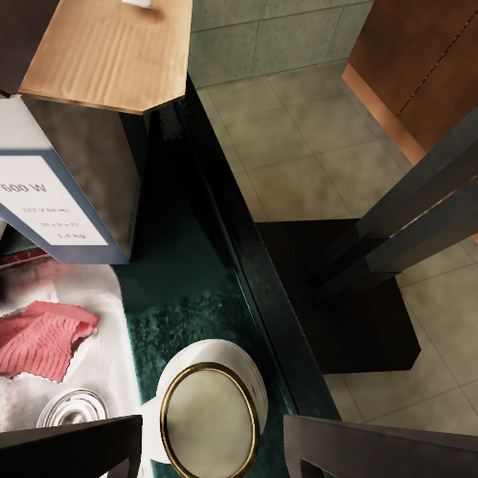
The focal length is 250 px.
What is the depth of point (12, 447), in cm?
3.1
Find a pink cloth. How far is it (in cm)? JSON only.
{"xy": [55, 333], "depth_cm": 40.5}
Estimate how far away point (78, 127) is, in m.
0.180
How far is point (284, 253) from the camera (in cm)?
103.5
